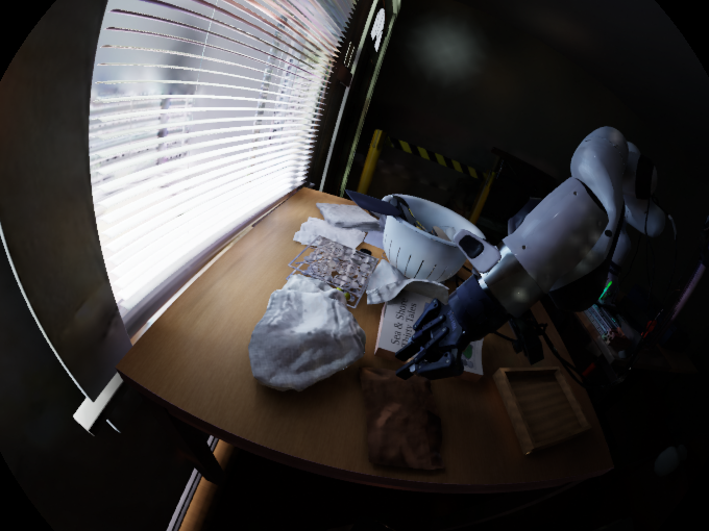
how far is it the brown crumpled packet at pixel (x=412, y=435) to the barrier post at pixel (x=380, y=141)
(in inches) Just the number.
49.0

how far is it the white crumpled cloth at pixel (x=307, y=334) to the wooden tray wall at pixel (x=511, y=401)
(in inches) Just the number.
14.3

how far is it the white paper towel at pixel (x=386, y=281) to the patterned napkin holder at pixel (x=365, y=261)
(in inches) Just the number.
2.5

